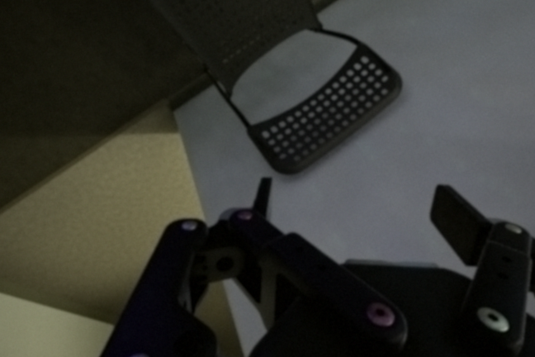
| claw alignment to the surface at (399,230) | right: 15.2 centimeters, down: 22.8 centimeters |
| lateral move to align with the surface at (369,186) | right: 12.1 centimeters |
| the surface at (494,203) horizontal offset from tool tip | right: 29.4 centimeters |
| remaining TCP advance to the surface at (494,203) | 27.3 centimeters |
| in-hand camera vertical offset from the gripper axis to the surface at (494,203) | down: 16.7 centimeters |
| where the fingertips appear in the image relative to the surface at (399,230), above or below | above |
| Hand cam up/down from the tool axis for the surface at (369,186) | down |
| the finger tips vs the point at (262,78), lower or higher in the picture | lower |
